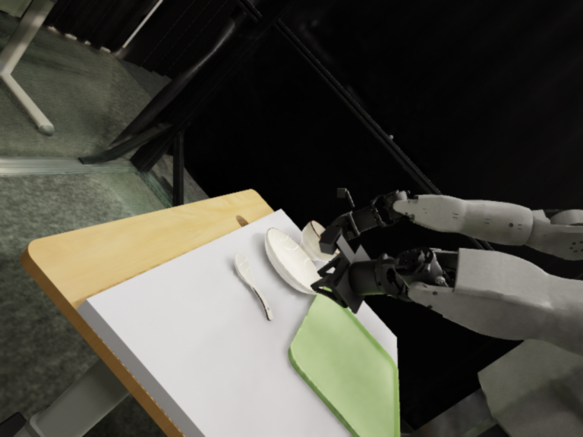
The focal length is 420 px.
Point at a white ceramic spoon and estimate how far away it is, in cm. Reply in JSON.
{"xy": [241, 256], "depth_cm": 75.5}
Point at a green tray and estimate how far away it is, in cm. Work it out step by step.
Position in the image: (352, 385)
Opposite edges: (303, 318), (399, 428)
Span in pixels = √((399 − 303)² + (428 − 318)²) = 146 px
True span ≈ 26.5 cm
Depth = focal length × true span / span in pixels = 420 × 26.5 / 146 = 76.2 cm
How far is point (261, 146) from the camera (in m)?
2.09
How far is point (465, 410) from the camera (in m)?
0.84
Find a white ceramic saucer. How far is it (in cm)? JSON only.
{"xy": [292, 271], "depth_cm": 92.1}
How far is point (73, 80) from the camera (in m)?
2.23
